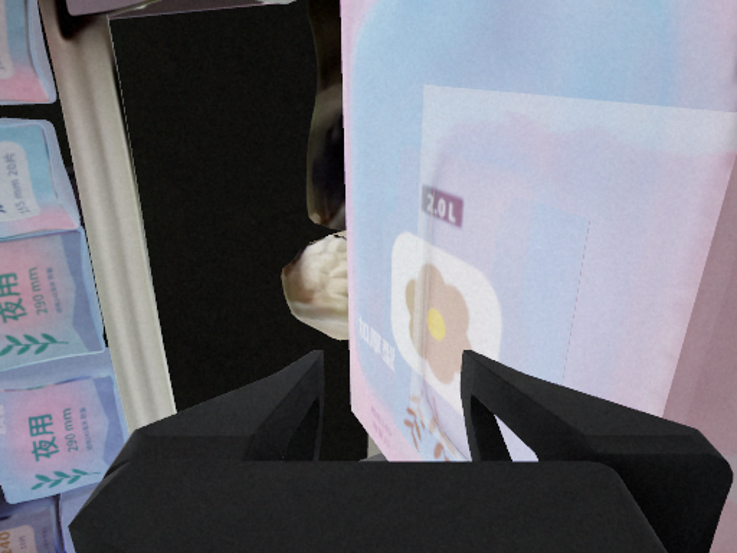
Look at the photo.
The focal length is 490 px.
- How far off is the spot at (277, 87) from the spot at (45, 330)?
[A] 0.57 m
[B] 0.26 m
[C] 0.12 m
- [A]
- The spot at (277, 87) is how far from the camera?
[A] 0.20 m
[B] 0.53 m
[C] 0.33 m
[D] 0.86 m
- [D]
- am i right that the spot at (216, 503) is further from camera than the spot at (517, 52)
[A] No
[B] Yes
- [A]
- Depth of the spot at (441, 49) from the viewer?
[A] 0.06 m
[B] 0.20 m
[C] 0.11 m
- [B]
